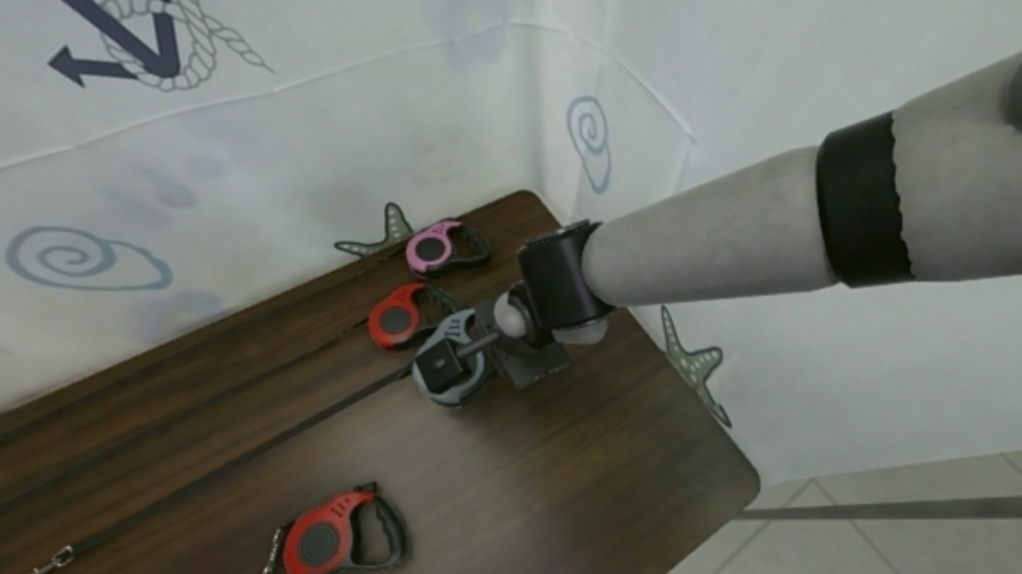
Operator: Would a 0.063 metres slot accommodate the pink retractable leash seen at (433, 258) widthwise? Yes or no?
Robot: No.
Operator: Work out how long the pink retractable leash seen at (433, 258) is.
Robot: 0.123 metres.
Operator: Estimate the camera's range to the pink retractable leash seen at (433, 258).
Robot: 0.619 metres.
